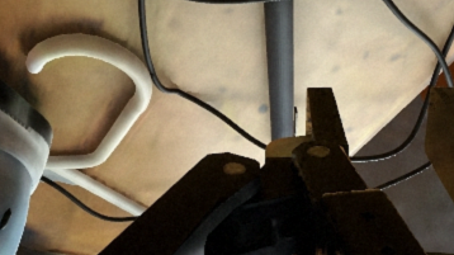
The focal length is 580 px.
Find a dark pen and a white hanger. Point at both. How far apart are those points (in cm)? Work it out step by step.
Dark pen: pixel (278, 50), depth ≈ 24.3 cm
White hanger: pixel (118, 55), depth ≈ 24.4 cm
Difference in the image plane ≈ 6.7 cm
Depth difference = 24.4 − 24.3 = 0.1 cm
Distance = √(difference in the image plane² + depth difference²) = √(6.7² + 0.1²) = 6.7 cm
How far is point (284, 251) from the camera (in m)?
0.122
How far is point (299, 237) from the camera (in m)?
0.122
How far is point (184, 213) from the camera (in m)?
0.103
